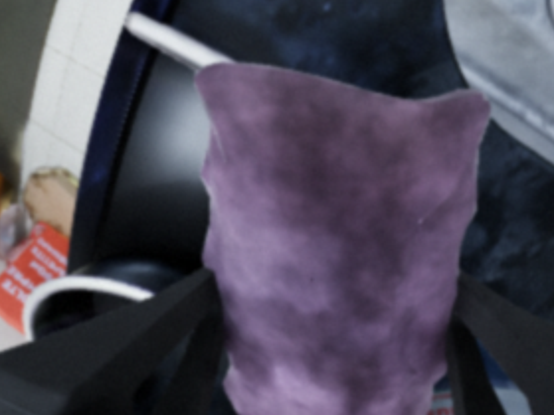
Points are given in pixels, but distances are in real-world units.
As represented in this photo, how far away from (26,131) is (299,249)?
1556 mm

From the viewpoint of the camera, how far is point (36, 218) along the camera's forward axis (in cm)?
145.8

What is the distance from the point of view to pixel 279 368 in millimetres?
103

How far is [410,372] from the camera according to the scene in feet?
0.316

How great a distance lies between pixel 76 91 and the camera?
3.835 feet

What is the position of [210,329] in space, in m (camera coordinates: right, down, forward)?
(-0.019, 0.034, 0.107)

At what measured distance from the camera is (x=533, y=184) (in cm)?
18.0

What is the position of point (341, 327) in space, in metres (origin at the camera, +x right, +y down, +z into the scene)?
(0.015, 0.029, 0.091)

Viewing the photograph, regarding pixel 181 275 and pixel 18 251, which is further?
pixel 18 251

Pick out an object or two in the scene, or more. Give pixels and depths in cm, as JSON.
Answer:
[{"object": "cleaning brush", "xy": [159, 36], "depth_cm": 16.3}]

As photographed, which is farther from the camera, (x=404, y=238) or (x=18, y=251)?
(x=18, y=251)

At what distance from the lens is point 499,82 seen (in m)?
0.322

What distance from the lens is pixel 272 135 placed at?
83 mm

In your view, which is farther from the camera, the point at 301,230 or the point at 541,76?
the point at 541,76

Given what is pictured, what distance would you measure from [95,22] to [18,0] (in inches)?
14.66

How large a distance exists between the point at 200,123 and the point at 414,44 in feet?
0.360

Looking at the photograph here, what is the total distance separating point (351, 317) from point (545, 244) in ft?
0.579

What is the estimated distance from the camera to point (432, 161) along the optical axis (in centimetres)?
8.2
